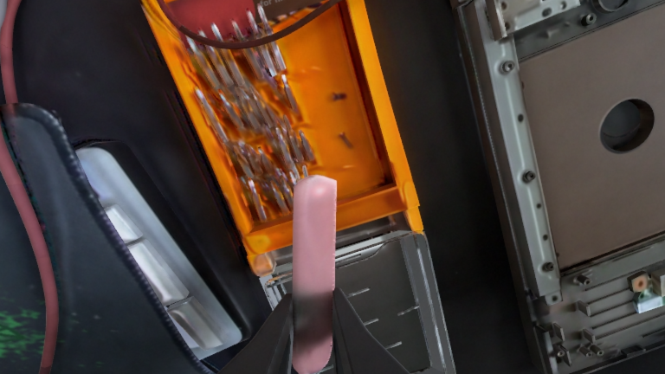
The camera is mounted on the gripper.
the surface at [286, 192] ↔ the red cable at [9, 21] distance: 13.6 cm.
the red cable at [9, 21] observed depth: 11.9 cm.
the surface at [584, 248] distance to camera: 15.6 cm.
